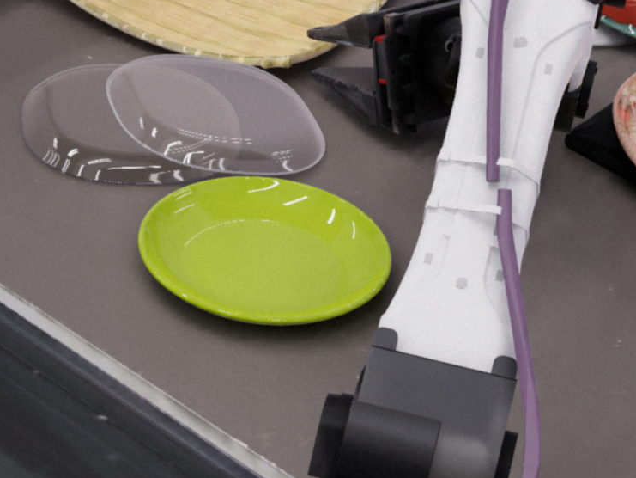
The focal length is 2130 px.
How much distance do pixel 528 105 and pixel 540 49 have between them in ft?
0.090

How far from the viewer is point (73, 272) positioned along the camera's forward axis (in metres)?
1.270

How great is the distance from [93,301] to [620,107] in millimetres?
401

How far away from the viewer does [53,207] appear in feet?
4.345

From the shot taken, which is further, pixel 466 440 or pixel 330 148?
pixel 330 148

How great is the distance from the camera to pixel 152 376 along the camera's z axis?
119.5cm

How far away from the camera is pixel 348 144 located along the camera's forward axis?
1426mm

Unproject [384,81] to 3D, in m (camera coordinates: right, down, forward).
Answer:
(0.044, -0.104, 1.398)

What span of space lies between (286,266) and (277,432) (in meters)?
0.152

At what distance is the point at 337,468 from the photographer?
3.073 ft

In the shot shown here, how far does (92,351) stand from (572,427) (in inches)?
10.90

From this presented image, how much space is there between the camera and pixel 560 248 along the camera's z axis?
1.351 m

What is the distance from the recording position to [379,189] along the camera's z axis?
138.5cm

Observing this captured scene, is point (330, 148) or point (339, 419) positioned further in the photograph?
point (330, 148)

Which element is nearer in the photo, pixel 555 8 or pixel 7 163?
pixel 555 8

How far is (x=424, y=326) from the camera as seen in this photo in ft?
3.116

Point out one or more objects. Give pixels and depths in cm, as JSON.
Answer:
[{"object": "yellow square tray", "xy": [219, 3], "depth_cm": 155.9}, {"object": "yellow green plate", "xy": [324, 241], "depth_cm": 131.7}, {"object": "clear plate", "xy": [228, 118], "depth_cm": 138.6}]

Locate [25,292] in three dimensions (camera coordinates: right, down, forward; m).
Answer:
(-0.171, 0.031, 1.248)
